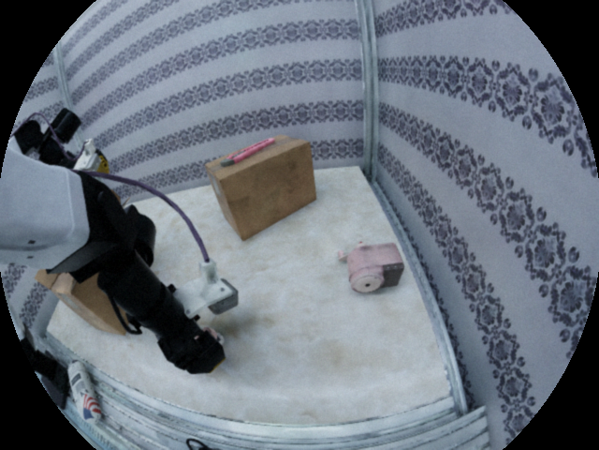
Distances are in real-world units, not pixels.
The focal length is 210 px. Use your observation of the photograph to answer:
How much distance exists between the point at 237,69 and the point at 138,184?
19.07 inches

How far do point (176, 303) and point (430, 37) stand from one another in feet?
1.83

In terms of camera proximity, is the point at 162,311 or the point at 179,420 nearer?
the point at 162,311

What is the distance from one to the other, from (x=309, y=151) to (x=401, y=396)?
0.51 m

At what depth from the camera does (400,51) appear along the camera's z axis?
31.6cm

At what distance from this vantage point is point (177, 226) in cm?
56.6

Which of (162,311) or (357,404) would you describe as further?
(357,404)

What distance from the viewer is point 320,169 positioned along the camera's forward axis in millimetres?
716

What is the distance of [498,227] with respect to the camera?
0.18 metres

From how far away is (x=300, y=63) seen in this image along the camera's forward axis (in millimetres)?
483

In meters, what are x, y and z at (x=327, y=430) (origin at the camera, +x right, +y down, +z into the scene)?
(0.039, 0.287, 0.189)

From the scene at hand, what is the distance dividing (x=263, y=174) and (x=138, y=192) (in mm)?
731

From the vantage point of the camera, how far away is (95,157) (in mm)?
270

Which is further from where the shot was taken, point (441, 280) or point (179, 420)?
point (441, 280)

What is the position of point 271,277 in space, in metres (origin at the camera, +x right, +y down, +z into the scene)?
(-0.054, 0.101, 0.394)

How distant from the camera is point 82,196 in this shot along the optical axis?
87 millimetres

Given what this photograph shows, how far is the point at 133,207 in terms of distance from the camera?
0.21 metres
